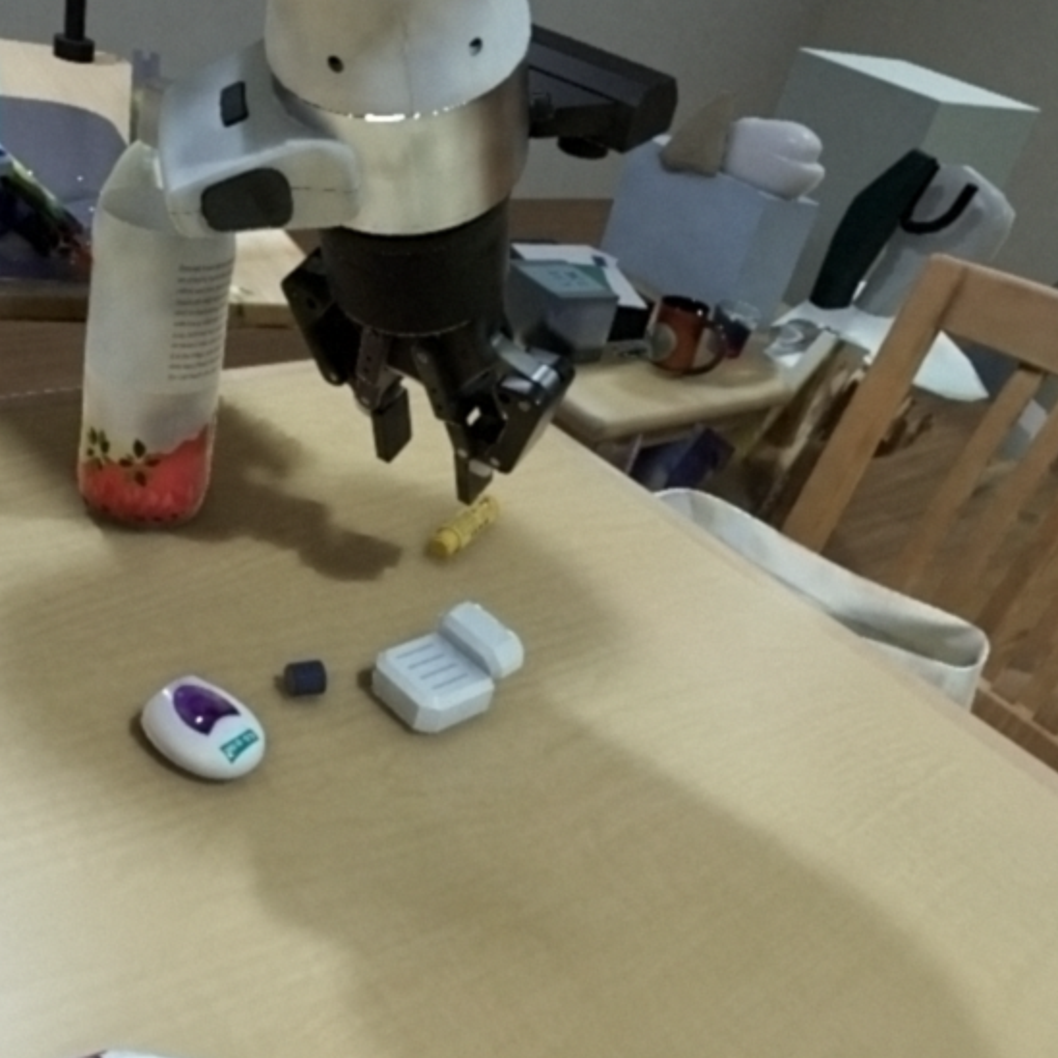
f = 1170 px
### the white earbud case at 458,668 how wide
(Unit: inches) No need to be exact. Answer in JSON.
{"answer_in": 2}

### I want to know how far the bottle at 153,352 is from the camera. (Unit: inches) No need to be exact. Answer in JSON.
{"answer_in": 21}

